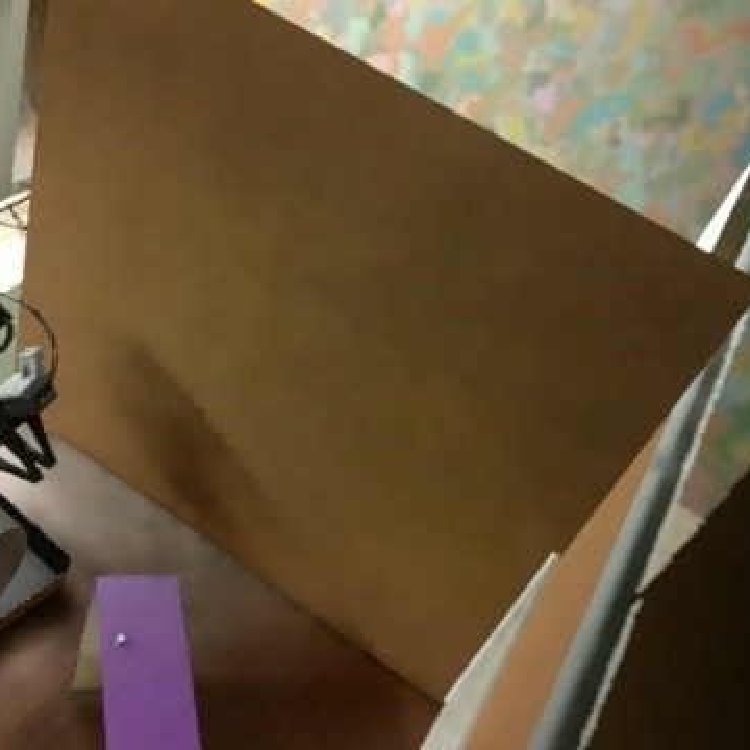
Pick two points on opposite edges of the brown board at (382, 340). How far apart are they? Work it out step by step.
Actual span ≈ 81.0 cm
Edges: (37, 101), (605, 495)
Span in the image = √((605 - 37)² + (495 - 101)²) = 691 px
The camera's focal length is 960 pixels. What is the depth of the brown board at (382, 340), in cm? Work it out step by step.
Distance from the camera = focal length · actual span / span in the image = 960 · 81.0 / 691 = 112.5 cm
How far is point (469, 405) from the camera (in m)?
1.07
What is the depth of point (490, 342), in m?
1.01
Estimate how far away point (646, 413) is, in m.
0.96
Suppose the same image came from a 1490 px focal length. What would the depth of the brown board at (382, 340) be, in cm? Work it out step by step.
Distance from the camera = focal length · actual span / span in the image = 1490 · 81.0 / 691 = 174.7 cm
